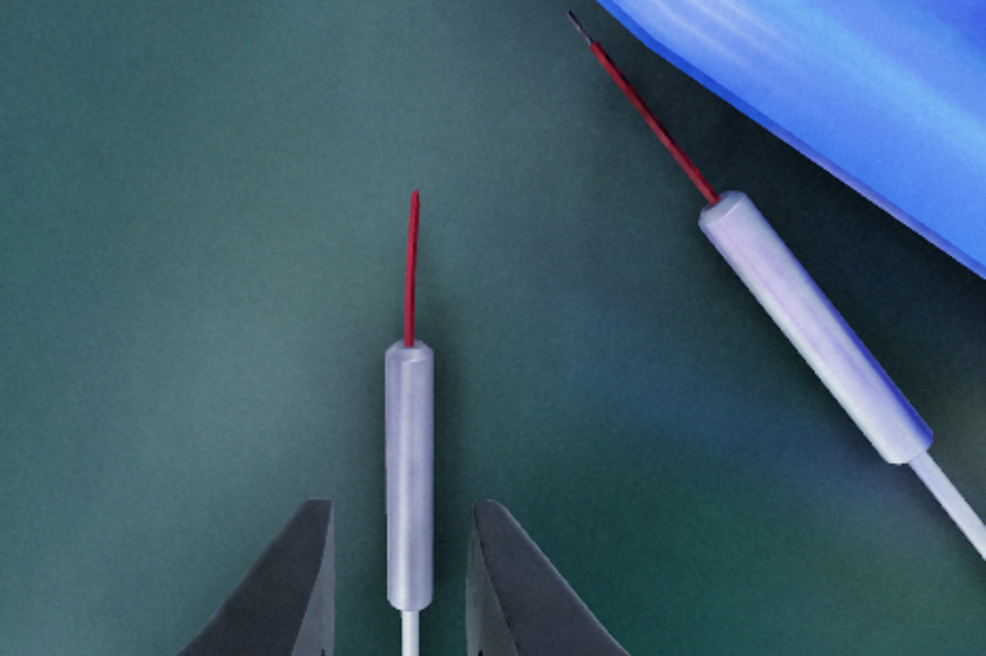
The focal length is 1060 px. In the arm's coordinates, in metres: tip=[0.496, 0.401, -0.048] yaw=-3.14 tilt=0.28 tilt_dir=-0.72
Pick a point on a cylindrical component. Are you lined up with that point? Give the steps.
Cylindrical component: at (405, 360)
Where the gripper would land: (443, 436)
Gap right in the picture ≈ -0.004 m
Gap up in the picture ≈ 0.013 m
Picture right, in the arm's axes = (cos(yaw), sin(yaw)) = (cos(-3.14), sin(-3.14)) = (-1.000, -0.002)
Picture up, in the arm's axes = (-sin(yaw), cos(yaw)) = (0.002, -1.000)
Move = gap right × picture right + gap up × picture up = -0.004 × (-1.000, -0.002) + 0.013 × (0.002, -1.000) = (0.004, -0.013) m
Target = tip + move = (0.496, 0.401) + (0.004, -0.013) = (0.500, 0.388) m
Length of the move = √(0.004² + (-0.013)²) = 0.014 m
Lined up (within 0.02 m)? 0.014 < 0.02, so yes
